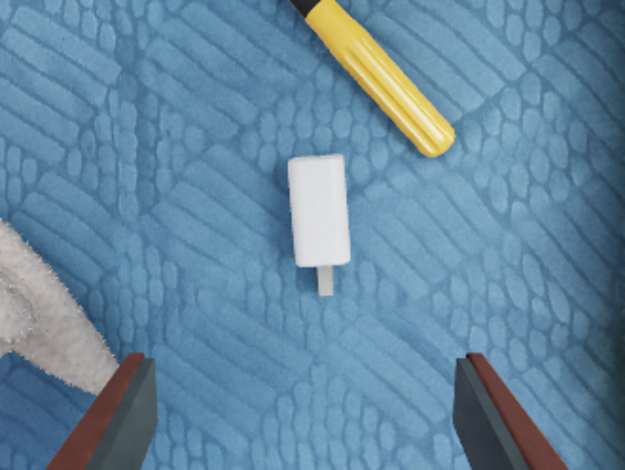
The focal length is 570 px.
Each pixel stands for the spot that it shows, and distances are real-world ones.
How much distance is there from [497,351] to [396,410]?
0.186ft

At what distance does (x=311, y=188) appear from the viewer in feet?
0.789

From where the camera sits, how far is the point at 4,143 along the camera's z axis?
28.5 centimetres

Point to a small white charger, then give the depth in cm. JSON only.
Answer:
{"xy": [313, 179], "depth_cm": 24.0}

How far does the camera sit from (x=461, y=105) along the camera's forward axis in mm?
262

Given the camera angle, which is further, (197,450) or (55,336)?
(197,450)

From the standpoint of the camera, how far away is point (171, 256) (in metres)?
0.284

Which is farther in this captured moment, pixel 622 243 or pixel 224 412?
pixel 224 412

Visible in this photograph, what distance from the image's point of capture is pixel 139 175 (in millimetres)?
278

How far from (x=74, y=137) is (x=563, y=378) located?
26.4 centimetres

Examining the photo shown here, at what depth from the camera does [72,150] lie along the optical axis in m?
0.280

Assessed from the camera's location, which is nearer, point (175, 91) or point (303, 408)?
point (175, 91)

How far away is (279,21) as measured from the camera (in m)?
0.264

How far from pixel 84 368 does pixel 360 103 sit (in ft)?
0.597

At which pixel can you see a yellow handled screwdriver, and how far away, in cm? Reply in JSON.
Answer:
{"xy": [347, 33], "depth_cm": 24.6}

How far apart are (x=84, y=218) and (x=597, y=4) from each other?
0.874 ft

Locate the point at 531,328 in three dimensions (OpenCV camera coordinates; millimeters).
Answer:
(104, 43, 282)

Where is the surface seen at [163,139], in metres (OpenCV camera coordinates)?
(-0.073, -0.048, 0.273)

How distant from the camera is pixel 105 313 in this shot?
0.969ft
